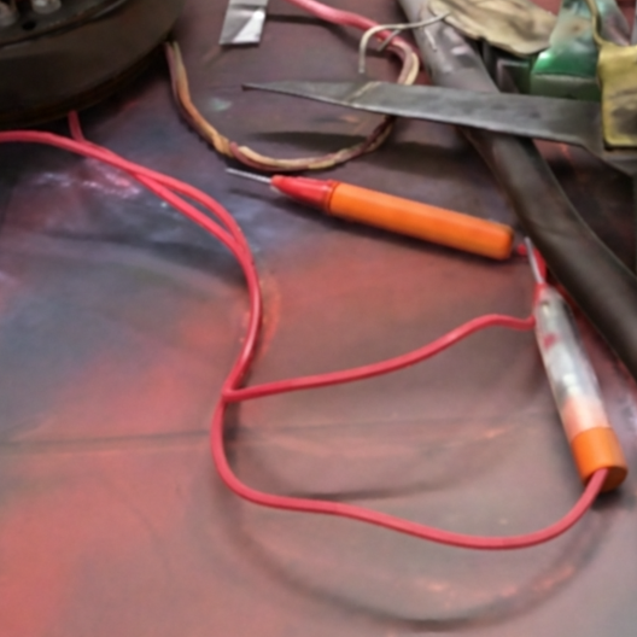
The picture puts the partly stripped wire located at <175, 60> at a depth of 17.2 inches.
Between the red wire located at <396, 524> and point <158, 122>, the greater distance from the camera belongs to point <158, 122>.
Seen from the camera, the beige scrap located at <527, 31> lies at a depth of 16.0 inches.
When point <307, 46> and point <453, 241> are compared by distance to the camera, the closer is point <453, 241>.
Of point <407, 413> and point <372, 97>, the one sitting further away is point <372, 97>.
The depth of point <27, 282> is 15.4 inches.
Measured in 3D, the distance from the red wire located at <396, 524> to the beige scrap located at <527, 31> is 7.2 inches.
The depth of point <621, 246> is 14.4 inches.
